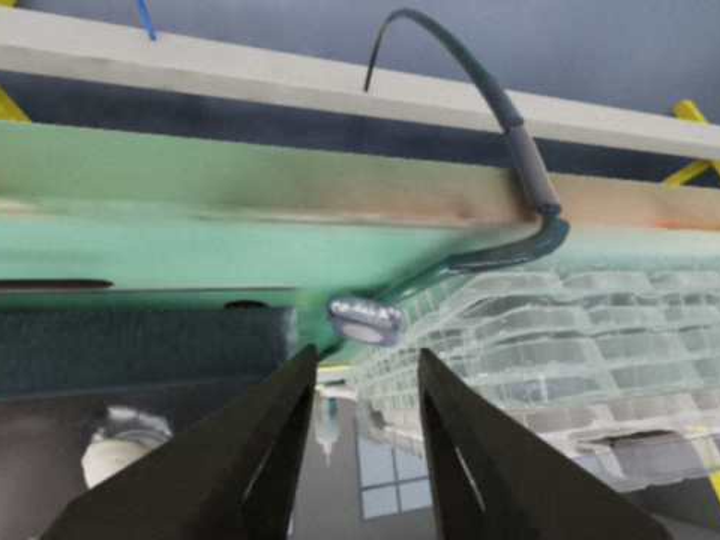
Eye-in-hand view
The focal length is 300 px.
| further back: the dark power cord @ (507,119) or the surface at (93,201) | the dark power cord @ (507,119) |
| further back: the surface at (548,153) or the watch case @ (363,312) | the surface at (548,153) |
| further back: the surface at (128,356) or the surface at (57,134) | the surface at (128,356) |
